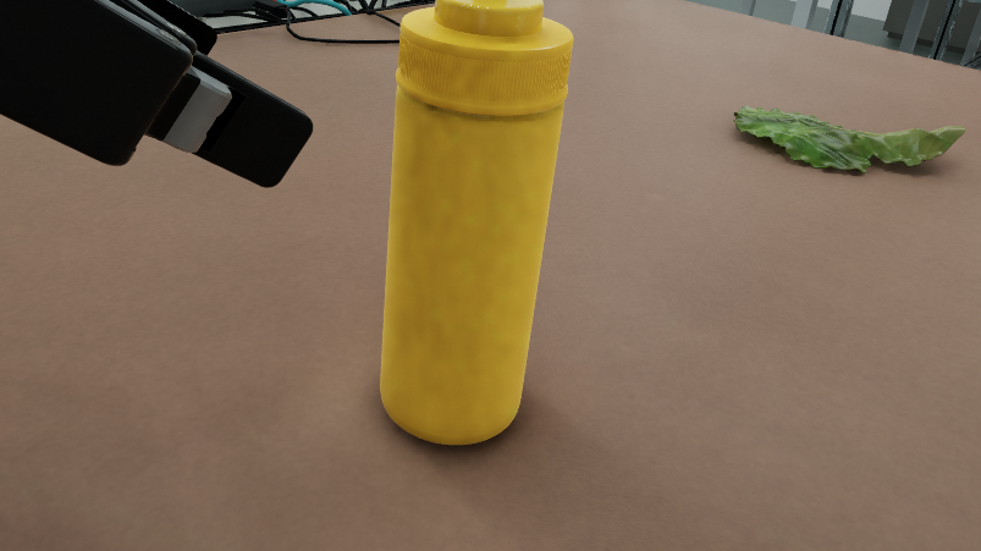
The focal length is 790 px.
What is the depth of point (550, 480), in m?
0.306
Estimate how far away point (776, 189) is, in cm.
57.6
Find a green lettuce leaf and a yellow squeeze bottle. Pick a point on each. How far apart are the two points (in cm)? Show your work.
Green lettuce leaf: pixel (820, 136), depth ≈ 64.4 cm
Yellow squeeze bottle: pixel (457, 348), depth ≈ 29.7 cm
Gap in the image plane ≈ 31.5 cm
Depth gap = 64.4 − 29.7 = 34.7 cm
Total distance = √(gap in the image plane² + depth gap²) = √(31.5² + 34.7²) = 46.9 cm
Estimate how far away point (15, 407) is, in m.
0.320
